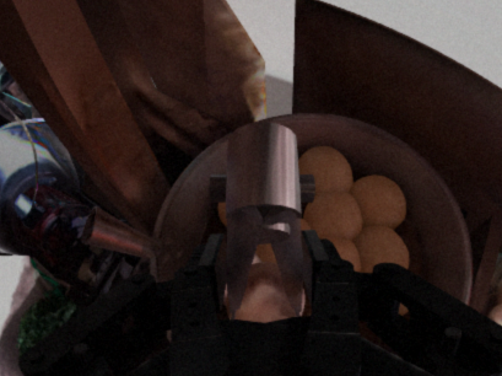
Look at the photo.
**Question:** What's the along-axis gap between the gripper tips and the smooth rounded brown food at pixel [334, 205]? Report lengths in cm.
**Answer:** I'd say 24.0 cm.

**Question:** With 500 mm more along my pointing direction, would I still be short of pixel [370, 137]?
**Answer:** No.

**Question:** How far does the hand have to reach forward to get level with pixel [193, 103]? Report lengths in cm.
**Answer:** Close to 32.2 cm.

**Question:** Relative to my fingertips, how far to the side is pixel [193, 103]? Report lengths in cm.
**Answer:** About 9.5 cm to the left.

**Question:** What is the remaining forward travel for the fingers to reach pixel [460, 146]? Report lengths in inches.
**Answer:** Estimated 10.2 in.

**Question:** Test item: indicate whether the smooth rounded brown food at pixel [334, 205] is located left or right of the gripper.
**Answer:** From what I can see, right.

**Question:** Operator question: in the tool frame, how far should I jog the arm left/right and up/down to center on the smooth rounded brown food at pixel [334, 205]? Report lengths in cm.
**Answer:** It's 8.9 cm to the right and 4.6 cm down.

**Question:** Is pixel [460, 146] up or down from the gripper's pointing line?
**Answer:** To aim directly at pixel [460, 146], the end effector must shift, in its own frame, up.

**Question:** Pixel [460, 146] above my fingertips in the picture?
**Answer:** Yes.

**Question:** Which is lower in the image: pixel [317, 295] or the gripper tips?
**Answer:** Pixel [317, 295] is lower in the image.

